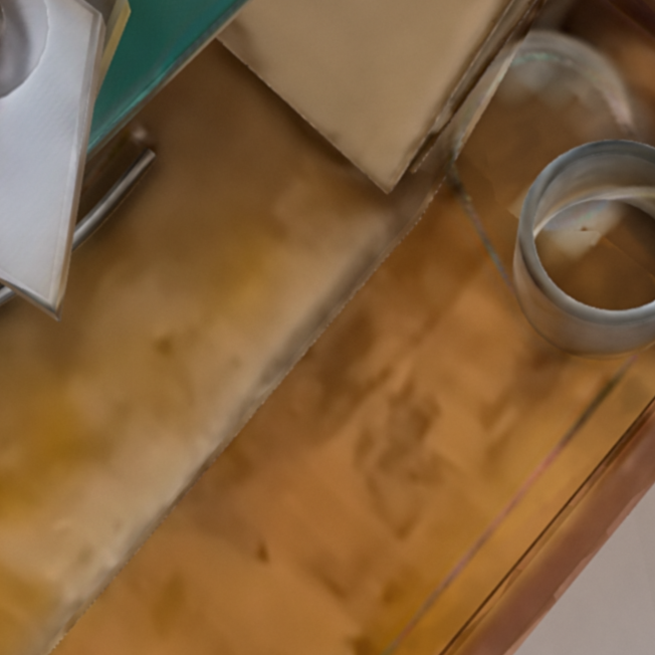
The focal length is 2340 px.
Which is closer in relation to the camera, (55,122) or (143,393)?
(55,122)

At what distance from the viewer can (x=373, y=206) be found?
84.1 centimetres

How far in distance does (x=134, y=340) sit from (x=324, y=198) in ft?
0.280

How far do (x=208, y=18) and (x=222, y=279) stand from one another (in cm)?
25.8

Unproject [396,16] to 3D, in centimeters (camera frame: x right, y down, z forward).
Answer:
(2.3, -10.5, 79.3)

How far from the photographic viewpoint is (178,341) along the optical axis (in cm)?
83.3

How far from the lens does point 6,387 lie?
0.830 m

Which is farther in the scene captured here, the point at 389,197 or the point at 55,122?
the point at 389,197

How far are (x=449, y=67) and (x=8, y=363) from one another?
18.9 centimetres

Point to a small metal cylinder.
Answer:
(620, 168)

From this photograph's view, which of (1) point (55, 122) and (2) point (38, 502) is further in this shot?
(2) point (38, 502)

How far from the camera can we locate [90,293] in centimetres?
83.6

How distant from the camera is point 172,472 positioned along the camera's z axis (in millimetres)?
824

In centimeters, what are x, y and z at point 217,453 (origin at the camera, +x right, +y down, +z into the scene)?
(-3.9, 4.5, 82.7)

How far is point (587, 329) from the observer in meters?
0.795

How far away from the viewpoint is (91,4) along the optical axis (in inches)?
20.20

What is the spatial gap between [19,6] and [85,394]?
14.03 inches

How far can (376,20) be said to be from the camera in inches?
31.36
